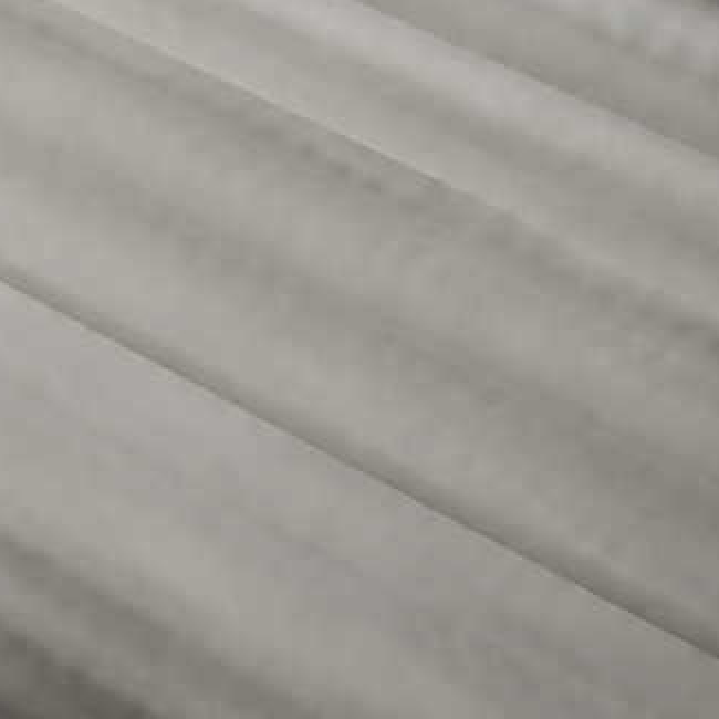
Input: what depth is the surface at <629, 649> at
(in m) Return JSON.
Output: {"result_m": 0.135}
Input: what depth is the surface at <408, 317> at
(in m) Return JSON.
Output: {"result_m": 0.135}
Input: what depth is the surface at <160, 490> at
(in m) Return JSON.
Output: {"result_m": 0.144}
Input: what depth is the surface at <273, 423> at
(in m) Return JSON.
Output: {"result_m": 0.142}
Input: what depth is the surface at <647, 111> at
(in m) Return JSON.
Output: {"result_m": 0.125}
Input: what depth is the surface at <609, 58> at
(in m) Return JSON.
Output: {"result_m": 0.124}
